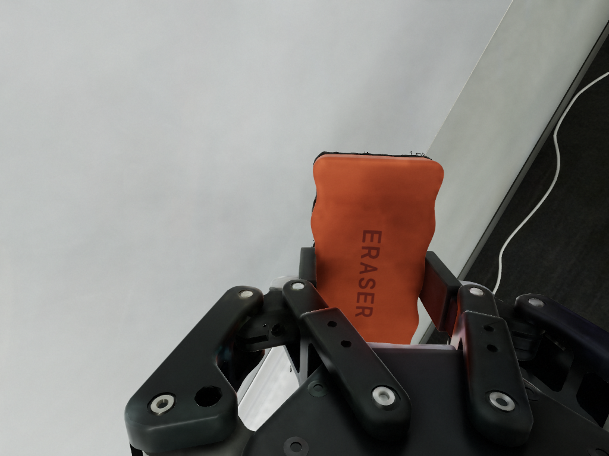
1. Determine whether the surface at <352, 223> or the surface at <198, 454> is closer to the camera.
the surface at <198, 454>
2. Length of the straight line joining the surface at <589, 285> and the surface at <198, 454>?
1198 mm
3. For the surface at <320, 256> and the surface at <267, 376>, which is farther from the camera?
the surface at <267, 376>
